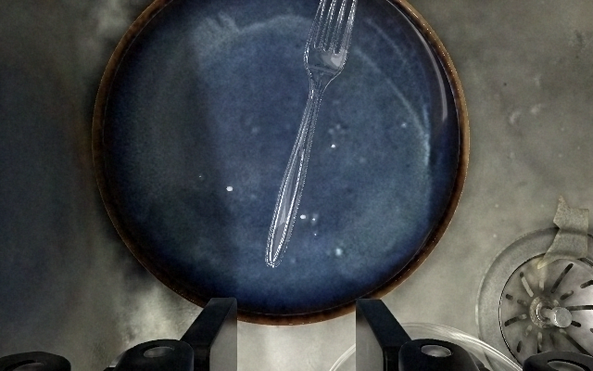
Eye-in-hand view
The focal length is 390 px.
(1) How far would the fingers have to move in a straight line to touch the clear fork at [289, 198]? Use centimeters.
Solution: 12.2
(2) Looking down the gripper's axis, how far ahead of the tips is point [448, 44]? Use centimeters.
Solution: 15.2
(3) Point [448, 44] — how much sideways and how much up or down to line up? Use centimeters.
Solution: right by 10.3; up by 14.0
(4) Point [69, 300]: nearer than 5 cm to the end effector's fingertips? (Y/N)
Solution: N
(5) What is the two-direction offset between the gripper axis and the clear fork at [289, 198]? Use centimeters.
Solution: left by 0.4; up by 3.6
